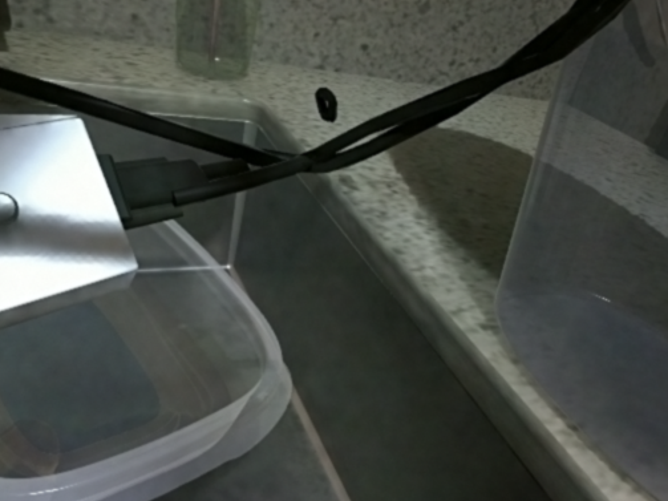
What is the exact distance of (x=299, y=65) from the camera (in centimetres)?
57.5

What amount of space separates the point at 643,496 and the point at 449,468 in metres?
0.08

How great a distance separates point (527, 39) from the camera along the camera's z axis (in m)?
0.66

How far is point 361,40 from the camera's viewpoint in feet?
1.92

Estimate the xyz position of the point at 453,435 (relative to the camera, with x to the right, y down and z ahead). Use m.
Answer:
(0.052, 0.080, 0.244)

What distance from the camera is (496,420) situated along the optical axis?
21.9 cm

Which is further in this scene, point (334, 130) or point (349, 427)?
point (334, 130)

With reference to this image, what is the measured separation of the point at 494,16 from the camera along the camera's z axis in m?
0.63

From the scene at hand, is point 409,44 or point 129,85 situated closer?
point 129,85

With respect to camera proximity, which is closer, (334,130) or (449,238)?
(449,238)

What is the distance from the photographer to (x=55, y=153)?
5.01 inches

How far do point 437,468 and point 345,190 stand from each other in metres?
0.16

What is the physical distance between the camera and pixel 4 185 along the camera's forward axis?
0.399 ft

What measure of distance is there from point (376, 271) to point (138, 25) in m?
0.34

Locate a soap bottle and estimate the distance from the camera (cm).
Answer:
(213, 23), 44.7 cm

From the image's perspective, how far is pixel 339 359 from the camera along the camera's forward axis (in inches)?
13.35

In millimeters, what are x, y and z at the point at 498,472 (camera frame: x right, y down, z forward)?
(64, 86, 219)

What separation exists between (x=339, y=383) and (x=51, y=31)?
367 mm
